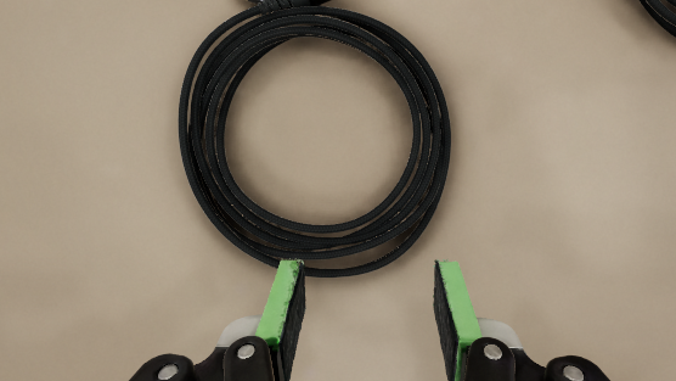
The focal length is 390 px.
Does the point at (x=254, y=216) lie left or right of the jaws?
left
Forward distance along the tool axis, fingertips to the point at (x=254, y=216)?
roughly 6.5 centimetres
